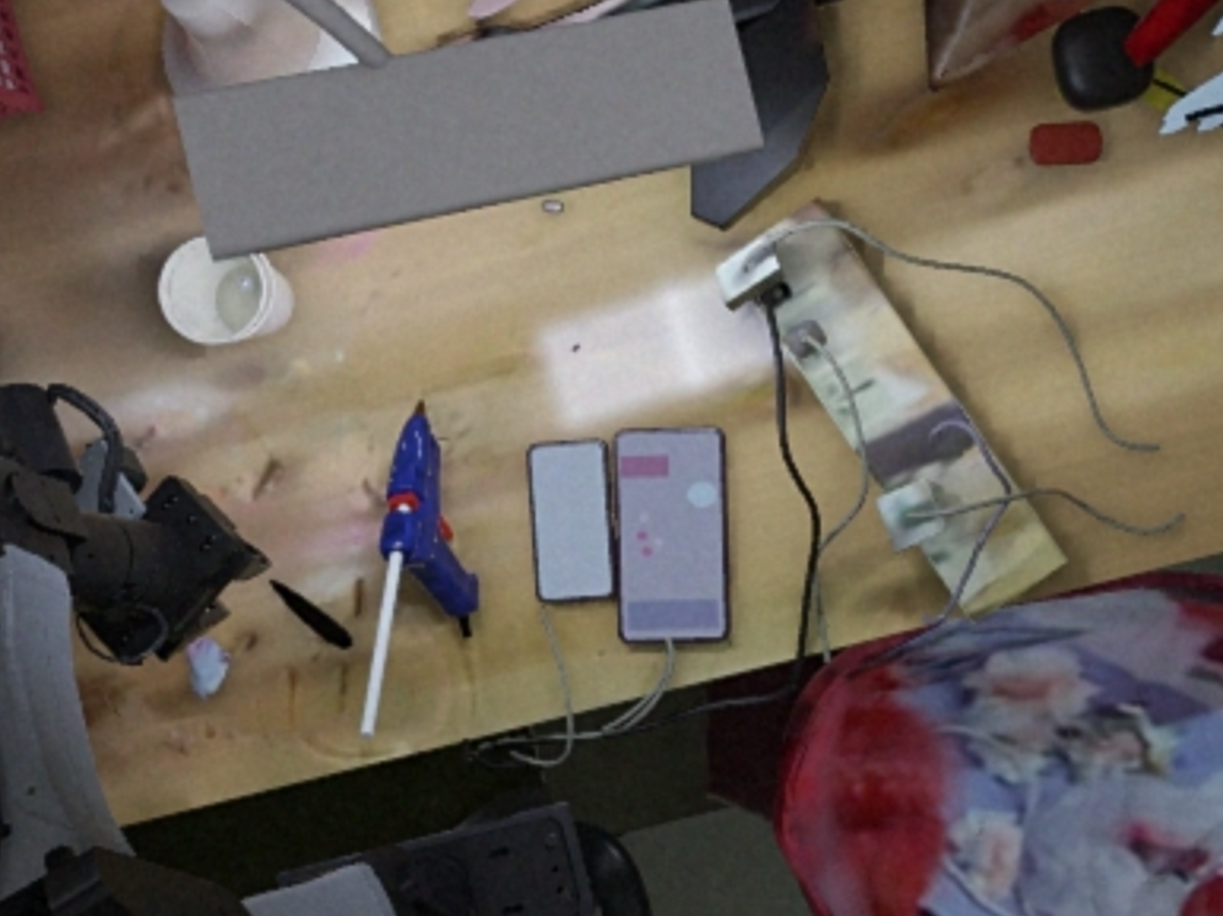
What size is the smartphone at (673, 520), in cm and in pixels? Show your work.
True size ≈ 15.0 cm
Edges: (673, 428), (673, 643)
Apparent size = 643 − 428 = 215 px
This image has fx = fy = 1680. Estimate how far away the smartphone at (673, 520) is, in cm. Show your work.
Depth = focal length × true size / apparent size = 1680 × 15.0 / 215 = 117.2 cm
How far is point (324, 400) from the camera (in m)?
1.197
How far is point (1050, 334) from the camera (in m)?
1.181
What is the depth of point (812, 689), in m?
1.393
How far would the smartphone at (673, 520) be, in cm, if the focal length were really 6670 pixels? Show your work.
Depth = focal length × true size / apparent size = 6670 × 15.0 / 215 = 465.3 cm
